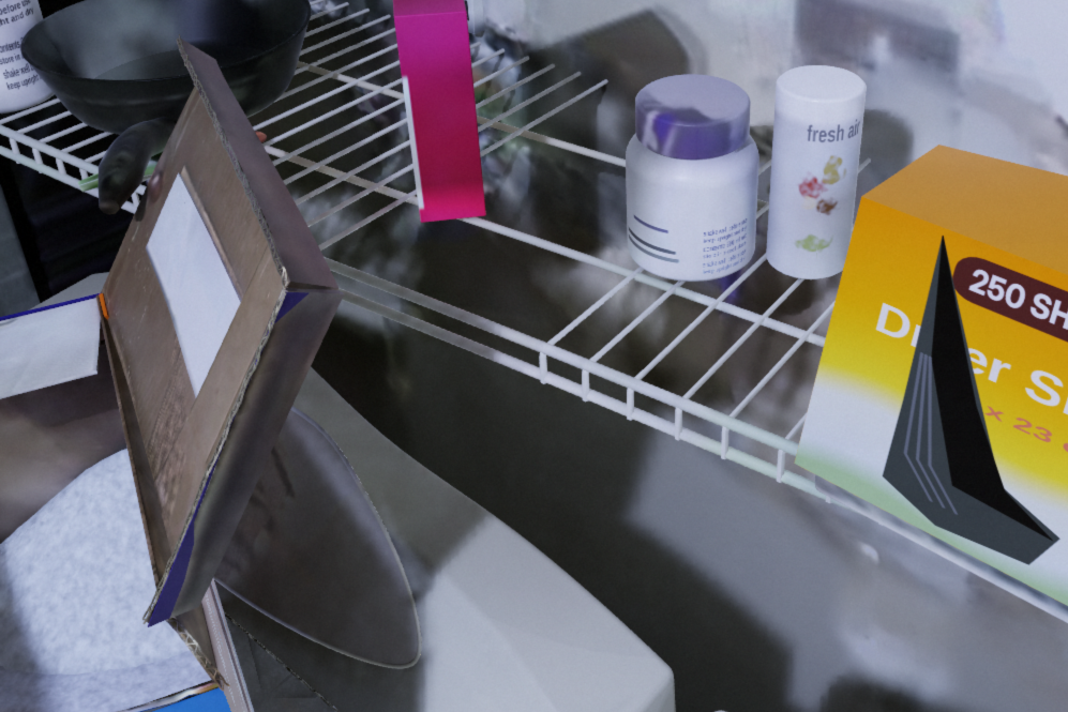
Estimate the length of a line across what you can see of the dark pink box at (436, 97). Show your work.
Actual span ~ 4.0 cm
Edge pixels: (405, 101), (474, 94)
Span in pixels = sqrt((474 - 405)**2 + (101 - 94)**2) = 69 px
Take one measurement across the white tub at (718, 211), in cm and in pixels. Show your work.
Actual span ~ 7.4 cm
Edge pixels: (626, 206), (757, 208)
Span in pixels = sqrt((757 - 626)**2 + (208 - 206)**2) = 131 px
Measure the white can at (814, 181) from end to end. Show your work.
Actual span ~ 12.0 cm
Edge pixels: (809, 279), (822, 65)
Span in pixels = sqrt((822 - 809)**2 + (279 - 65)**2) = 214 px
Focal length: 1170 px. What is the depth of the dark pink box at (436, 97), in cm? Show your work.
Depth = focal length * actual span / span in pixels = 1170 * 4.0 / 69 = 67.8 cm
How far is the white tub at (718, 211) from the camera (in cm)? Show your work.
Depth = focal length * actual span / span in pixels = 1170 * 7.4 / 131 = 66.1 cm
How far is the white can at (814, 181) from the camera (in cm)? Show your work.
Depth = focal length * actual span / span in pixels = 1170 * 12.0 / 214 = 65.6 cm
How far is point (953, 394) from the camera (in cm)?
43.5
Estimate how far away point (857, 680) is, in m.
1.048
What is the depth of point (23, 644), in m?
0.681
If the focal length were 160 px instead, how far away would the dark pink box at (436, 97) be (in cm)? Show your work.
Depth = focal length * actual span / span in pixels = 160 * 4.0 / 69 = 9.3 cm
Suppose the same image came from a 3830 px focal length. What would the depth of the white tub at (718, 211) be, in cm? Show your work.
Depth = focal length * actual span / span in pixels = 3830 * 7.4 / 131 = 216.4 cm
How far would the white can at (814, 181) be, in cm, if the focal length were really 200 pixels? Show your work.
Depth = focal length * actual span / span in pixels = 200 * 12.0 / 214 = 11.2 cm
